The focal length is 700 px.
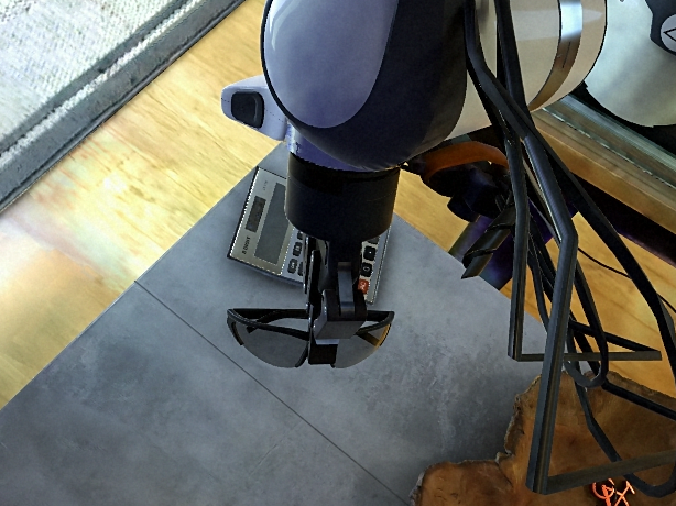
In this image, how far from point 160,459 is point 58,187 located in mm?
1059

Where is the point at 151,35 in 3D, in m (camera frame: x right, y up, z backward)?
(-0.451, 0.525, -1.682)

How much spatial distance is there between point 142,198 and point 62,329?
12.79 inches

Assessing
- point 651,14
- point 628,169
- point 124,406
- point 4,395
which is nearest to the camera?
point 124,406

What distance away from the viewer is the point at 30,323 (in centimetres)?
134.8

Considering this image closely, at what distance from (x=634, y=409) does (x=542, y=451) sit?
496 millimetres

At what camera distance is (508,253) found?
987mm

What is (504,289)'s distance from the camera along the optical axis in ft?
5.104

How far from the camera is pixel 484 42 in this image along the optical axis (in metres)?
0.274

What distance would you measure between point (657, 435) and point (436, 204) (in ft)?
3.436

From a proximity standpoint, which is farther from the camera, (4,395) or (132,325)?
(4,395)

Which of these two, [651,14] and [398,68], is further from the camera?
[651,14]

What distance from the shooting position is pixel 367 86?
0.857 ft

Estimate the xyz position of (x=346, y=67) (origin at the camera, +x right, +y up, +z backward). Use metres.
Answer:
(0.003, 0.070, -0.261)

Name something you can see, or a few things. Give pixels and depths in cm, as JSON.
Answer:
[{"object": "black sunglasses", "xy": [261, 334], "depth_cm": 54.4}, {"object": "red bicycle keychain", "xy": [606, 499], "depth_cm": 59.9}]

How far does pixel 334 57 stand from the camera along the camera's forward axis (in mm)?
262

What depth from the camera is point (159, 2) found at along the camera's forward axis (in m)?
1.729

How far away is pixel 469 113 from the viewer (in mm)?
294
